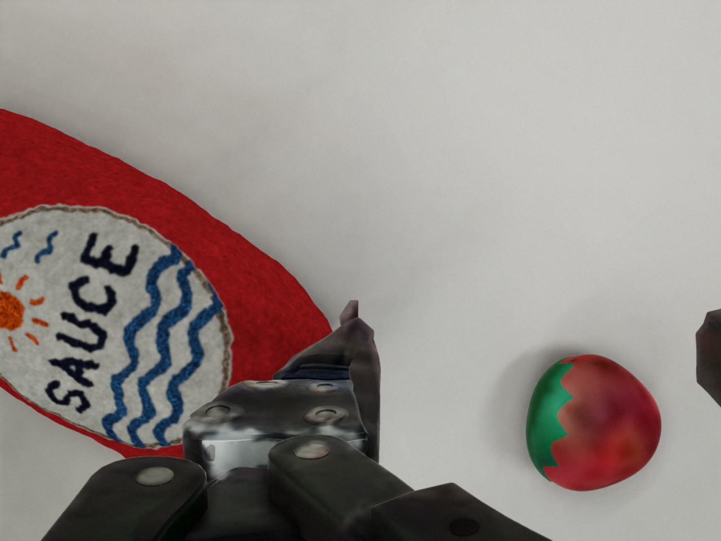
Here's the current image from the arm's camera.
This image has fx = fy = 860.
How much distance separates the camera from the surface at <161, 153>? approximately 292 mm
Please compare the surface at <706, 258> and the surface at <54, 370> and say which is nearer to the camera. the surface at <54, 370>
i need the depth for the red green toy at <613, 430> approximately 273 mm
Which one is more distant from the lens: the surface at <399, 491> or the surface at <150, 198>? the surface at <150, 198>
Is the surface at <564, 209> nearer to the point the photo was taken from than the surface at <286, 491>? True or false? false
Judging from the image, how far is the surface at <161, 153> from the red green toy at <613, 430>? approximately 175 mm
